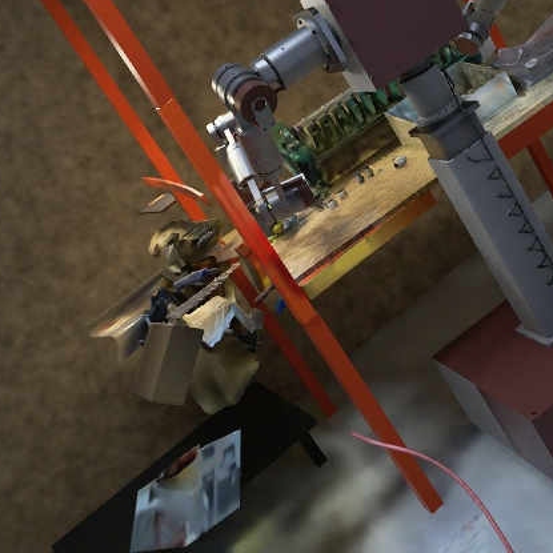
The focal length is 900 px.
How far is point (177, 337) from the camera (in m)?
2.164
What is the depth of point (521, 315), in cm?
242.5
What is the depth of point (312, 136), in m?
2.807
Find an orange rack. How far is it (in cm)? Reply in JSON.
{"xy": [196, 156], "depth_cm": 217.7}
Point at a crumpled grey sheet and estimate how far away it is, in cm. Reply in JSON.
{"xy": [521, 60], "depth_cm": 296.4}
